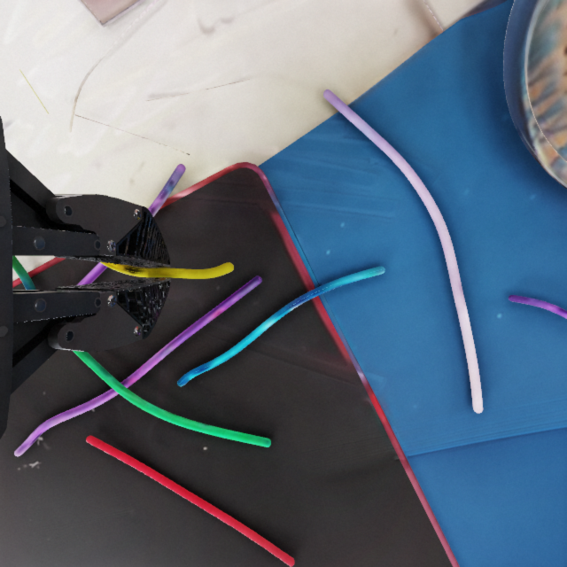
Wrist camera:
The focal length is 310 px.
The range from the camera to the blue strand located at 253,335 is 22.8 cm.
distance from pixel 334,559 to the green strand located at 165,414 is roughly 17.5 cm
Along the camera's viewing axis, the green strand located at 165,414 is 23.0 cm out.
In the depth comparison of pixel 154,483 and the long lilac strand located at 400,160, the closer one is the long lilac strand located at 400,160.
